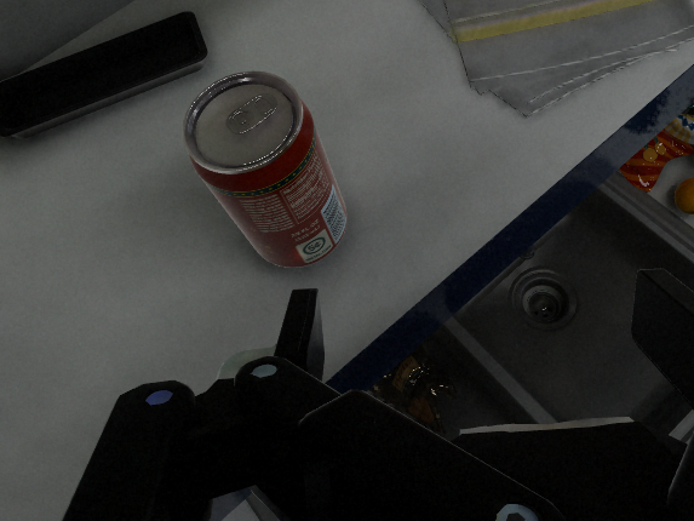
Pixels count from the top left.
Operator: Could you work out how far sideways the hand has to go to line up with the grey striped rectangle at pixel 514,30?
[a] right by 7 cm
[b] left by 7 cm
Robot: a
Operator: Is the red soda can less than 18 cm from the gripper's fingertips?
[a] No
[b] Yes
Robot: b
Operator: how far do the fingers have to go forward to get to the narrow black box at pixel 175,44
[a] 10 cm
[b] 30 cm
[c] 17 cm
Robot: b
Operator: What distance separates the grey striped rectangle at pixel 514,30 from the camera?
[a] 39 cm
[b] 73 cm
Robot: a
Operator: Which lies nearer to the arm's fingertips, the surface at 56,209 or the surface at 36,464?
[a] the surface at 56,209
[b] the surface at 36,464
Robot: b
Operator: You're trying to reach the narrow black box. Move left or right?
[a] left
[b] right
Robot: a
Operator: Is the surface at 431,107 within 1.3 cm of the gripper's line of approach?
[a] No
[b] Yes
Robot: a
